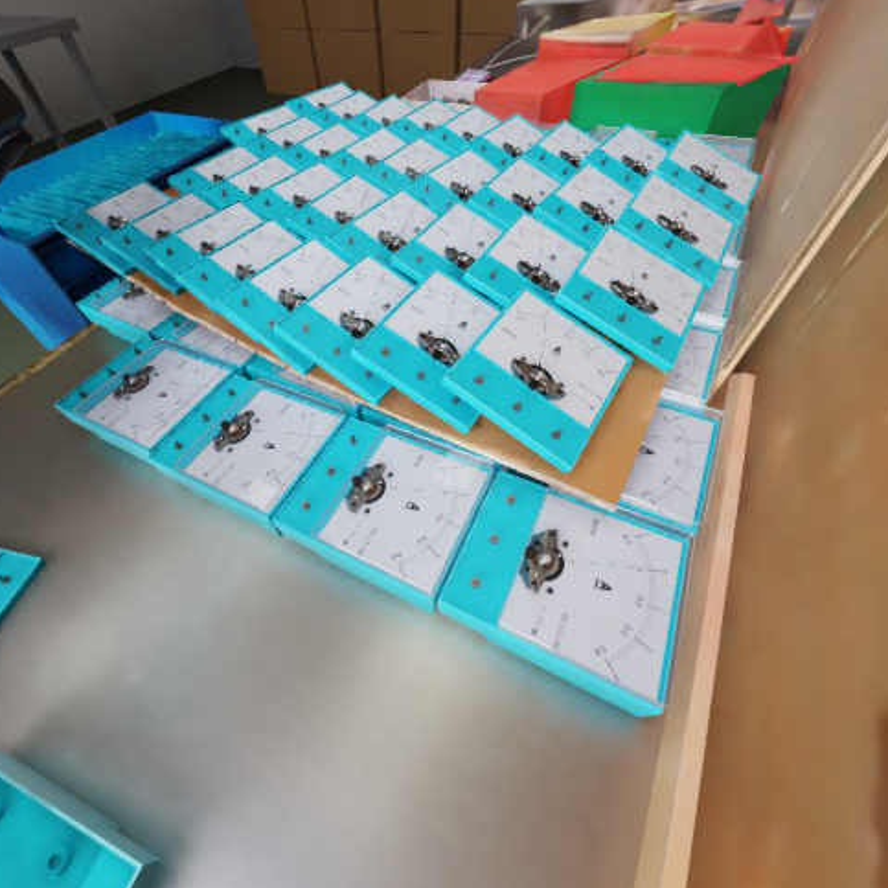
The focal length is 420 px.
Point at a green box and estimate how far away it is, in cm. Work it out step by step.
Pixel: (660, 105)
Endpoints: (571, 100), (771, 102)
Apparent size = sqrt((771 - 571)^2 + (102 - 100)^2) = 200 px
Real size ≈ 26.8 cm
Distance = focal length * real size / apparent size = 420 * 26.8 / 200 = 56.3 cm
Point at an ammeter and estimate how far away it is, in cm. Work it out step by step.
Pixel: (548, 592)
Endpoints: (546, 669), (621, 507)
Apparent size = sqrt((621 - 546)^2 + (669 - 507)^2) = 179 px
Real size ≈ 9.9 cm
Distance = focal length * real size / apparent size = 420 * 9.9 / 179 = 23.2 cm
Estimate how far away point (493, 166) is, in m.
0.47
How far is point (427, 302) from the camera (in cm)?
31.7
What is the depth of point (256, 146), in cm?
53.8
